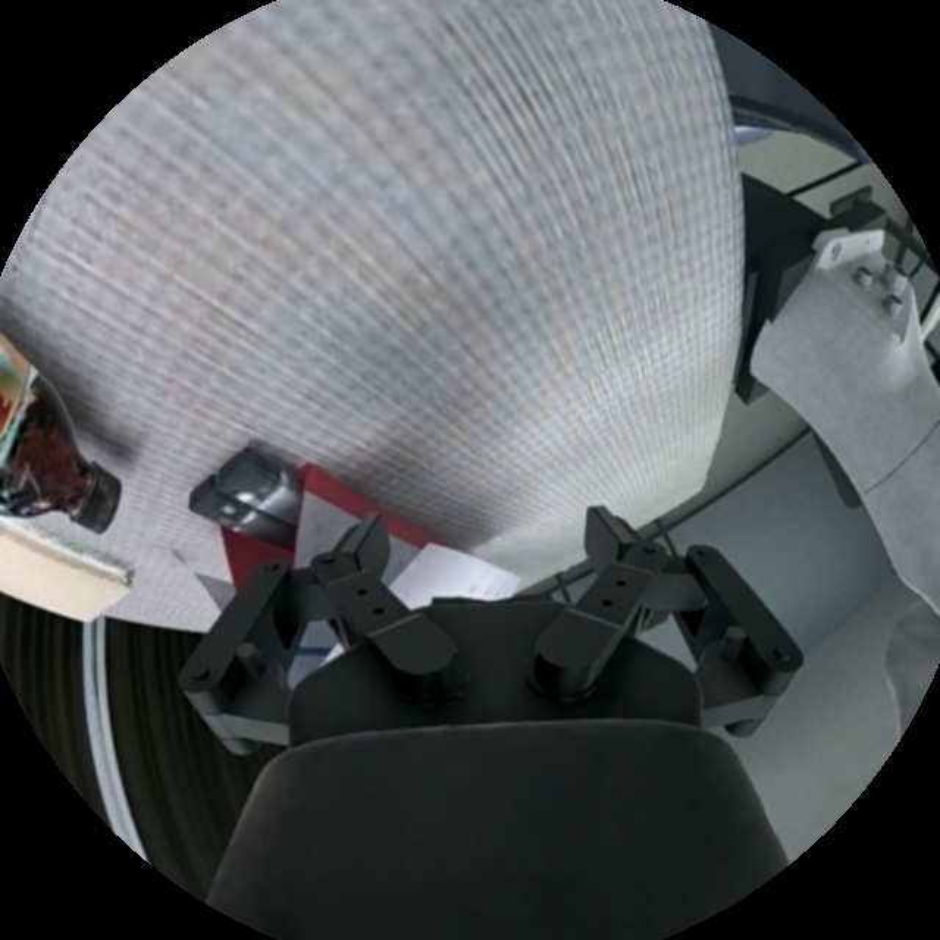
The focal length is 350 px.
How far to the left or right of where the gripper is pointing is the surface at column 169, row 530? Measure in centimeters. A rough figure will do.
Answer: Probably 22 centimeters to the left.
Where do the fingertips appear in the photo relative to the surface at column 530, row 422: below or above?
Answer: The fingertips appear below the surface at column 530, row 422 in the photo.
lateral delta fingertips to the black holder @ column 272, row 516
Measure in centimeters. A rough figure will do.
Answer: Roughly 12 centimeters to the left for the black holder @ column 272, row 516.
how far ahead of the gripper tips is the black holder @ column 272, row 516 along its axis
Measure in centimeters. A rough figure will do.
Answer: Around 3 centimeters to go.
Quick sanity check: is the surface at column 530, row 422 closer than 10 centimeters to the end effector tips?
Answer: yes
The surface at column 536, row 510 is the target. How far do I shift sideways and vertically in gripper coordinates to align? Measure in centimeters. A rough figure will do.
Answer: In the gripper's frame, pointing the fingers straight at the surface at column 536, row 510 calls for a shift of 5 centimeters to the right and 6 centimeters down.
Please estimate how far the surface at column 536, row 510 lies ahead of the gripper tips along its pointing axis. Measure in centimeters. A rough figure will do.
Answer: 17 centimeters forward.
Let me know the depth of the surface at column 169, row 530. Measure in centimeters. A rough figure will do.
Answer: The surface at column 169, row 530 sits about 18 centimeters away.
